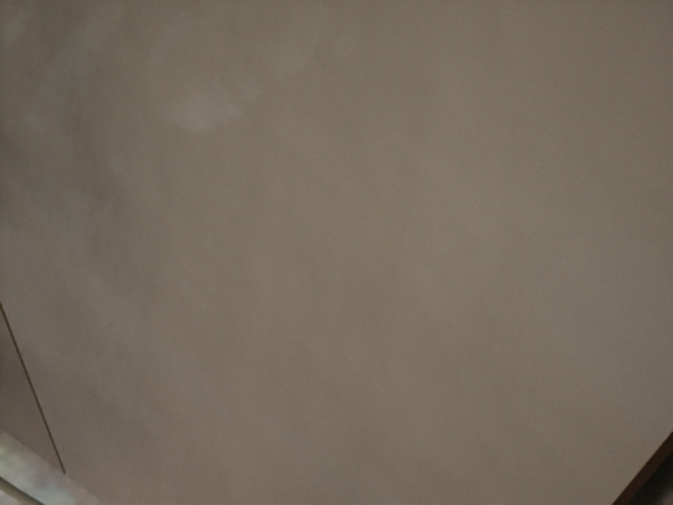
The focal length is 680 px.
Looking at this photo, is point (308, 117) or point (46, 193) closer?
point (308, 117)

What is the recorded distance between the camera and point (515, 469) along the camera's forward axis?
1.048 feet

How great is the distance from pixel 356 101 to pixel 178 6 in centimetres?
8.1

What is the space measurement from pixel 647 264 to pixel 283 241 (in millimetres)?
155

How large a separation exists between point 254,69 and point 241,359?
191mm

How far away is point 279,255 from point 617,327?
0.15m

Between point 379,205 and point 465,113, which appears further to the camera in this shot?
point 379,205

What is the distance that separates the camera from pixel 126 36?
0.945ft

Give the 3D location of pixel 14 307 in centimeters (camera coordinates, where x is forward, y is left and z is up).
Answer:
(53.9, 25.4, -4.3)

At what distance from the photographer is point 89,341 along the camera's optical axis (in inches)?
19.65

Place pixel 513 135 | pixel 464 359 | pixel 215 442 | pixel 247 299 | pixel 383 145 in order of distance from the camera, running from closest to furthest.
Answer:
pixel 513 135, pixel 383 145, pixel 464 359, pixel 247 299, pixel 215 442

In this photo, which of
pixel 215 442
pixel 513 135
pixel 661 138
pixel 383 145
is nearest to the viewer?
pixel 661 138

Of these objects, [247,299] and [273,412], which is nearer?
[247,299]

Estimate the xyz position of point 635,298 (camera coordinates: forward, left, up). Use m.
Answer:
(0.230, -0.101, -0.015)

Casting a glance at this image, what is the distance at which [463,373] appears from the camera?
300 millimetres

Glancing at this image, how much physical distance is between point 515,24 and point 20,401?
64.1cm

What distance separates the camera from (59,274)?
46.1cm

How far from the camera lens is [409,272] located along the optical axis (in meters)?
0.28

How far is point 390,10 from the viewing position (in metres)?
0.22

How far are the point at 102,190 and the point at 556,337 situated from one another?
0.806ft

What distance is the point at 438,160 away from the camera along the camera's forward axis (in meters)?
0.24

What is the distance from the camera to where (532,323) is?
26.1cm

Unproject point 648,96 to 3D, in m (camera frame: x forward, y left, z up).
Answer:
(0.190, -0.087, 0.043)
